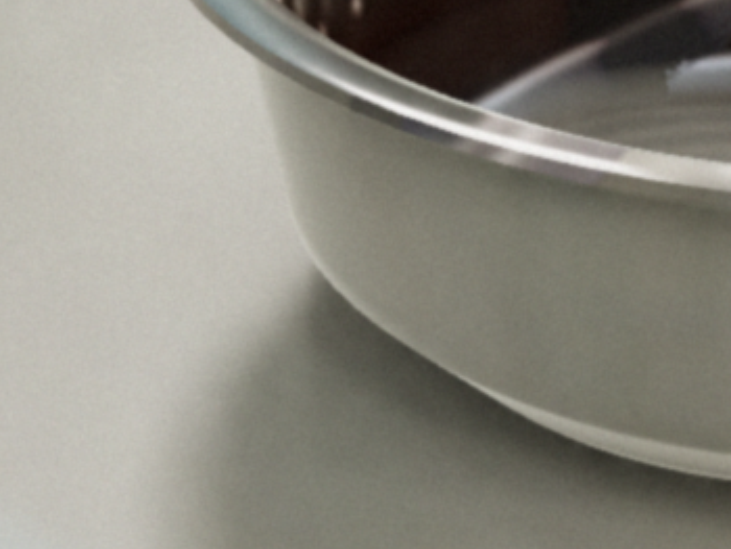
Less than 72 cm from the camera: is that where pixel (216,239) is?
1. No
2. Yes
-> 2.
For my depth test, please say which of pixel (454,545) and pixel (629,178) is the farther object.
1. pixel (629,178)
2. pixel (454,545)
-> 2.
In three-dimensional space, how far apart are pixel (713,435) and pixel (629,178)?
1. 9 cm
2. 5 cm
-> 2.
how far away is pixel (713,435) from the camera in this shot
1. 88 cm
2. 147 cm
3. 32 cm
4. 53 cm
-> 3.
